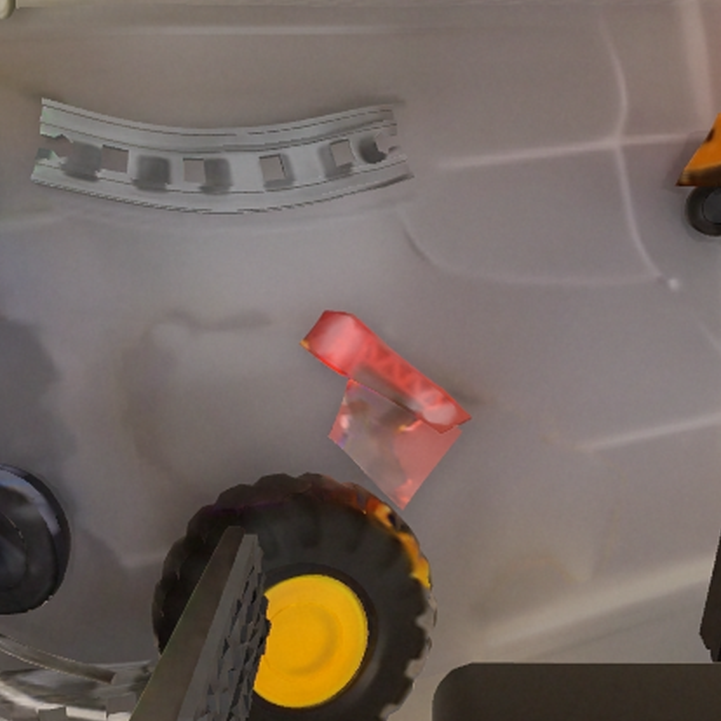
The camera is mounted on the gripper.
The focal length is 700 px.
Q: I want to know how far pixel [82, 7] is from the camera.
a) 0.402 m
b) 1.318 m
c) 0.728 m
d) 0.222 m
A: d
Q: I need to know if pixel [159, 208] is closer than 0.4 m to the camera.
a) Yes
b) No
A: a
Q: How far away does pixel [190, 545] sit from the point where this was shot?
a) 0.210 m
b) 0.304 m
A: a
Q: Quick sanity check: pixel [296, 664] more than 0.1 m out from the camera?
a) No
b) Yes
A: b
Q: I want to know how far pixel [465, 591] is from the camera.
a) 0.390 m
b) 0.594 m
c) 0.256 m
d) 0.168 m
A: c
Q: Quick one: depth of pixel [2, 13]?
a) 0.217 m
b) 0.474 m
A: a
